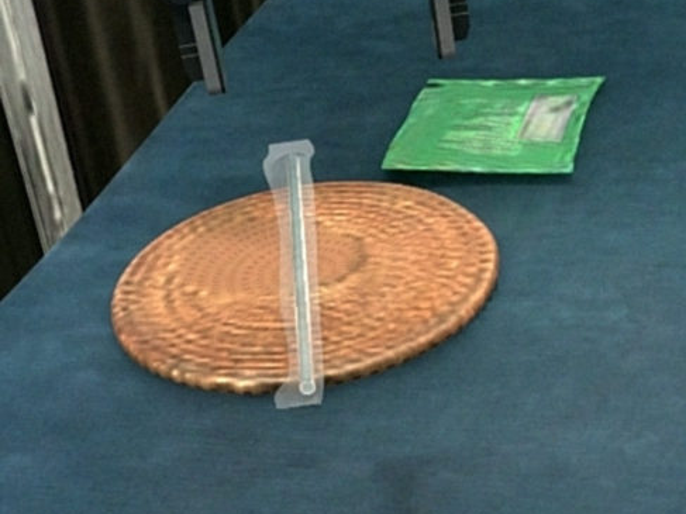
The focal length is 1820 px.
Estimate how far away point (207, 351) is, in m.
0.693
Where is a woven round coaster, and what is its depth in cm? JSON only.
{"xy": [435, 254], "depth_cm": 73.9}
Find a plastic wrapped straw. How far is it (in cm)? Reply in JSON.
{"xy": [307, 348], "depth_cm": 67.6}
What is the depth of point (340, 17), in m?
0.974
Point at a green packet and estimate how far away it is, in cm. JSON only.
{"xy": [458, 127], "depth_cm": 83.3}
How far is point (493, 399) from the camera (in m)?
0.660
